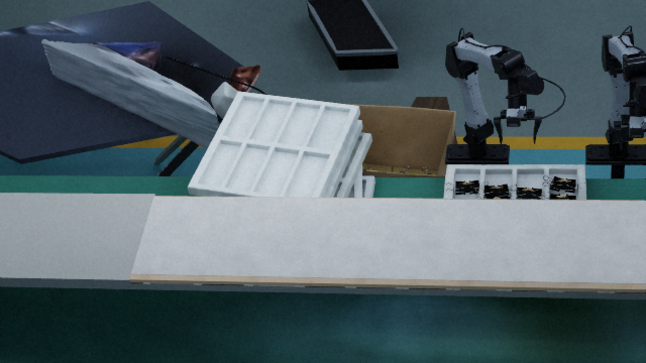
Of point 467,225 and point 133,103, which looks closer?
point 467,225

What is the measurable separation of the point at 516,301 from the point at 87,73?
183.1 cm

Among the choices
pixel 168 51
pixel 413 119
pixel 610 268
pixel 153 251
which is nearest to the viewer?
pixel 610 268

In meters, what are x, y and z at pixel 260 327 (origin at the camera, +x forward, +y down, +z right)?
(4.301, 0.443, -0.189)

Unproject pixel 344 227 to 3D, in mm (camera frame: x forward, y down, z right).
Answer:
(4204, 136, 64)

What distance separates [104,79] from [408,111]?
109.2 centimetres

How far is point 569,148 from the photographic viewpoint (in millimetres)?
5730

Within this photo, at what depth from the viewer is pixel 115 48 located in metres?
5.283

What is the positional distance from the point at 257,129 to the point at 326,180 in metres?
0.369

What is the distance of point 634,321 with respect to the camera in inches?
163.12

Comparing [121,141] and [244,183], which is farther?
[121,141]

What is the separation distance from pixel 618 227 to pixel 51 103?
220.4 centimetres

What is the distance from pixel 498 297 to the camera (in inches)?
168.06

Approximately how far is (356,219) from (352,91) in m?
1.988

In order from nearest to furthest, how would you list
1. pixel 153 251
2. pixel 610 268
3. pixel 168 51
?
pixel 610 268, pixel 153 251, pixel 168 51

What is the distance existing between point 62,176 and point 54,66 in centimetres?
55.0

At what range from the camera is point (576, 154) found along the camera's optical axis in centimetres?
570.1

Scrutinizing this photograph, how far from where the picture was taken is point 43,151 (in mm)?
5016

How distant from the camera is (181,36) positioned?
5.390 metres

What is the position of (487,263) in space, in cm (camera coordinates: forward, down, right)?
(403.5, 23.4, 46.8)

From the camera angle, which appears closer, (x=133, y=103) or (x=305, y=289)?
(x=305, y=289)

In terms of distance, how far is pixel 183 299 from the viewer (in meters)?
4.418

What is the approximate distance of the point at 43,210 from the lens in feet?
14.501
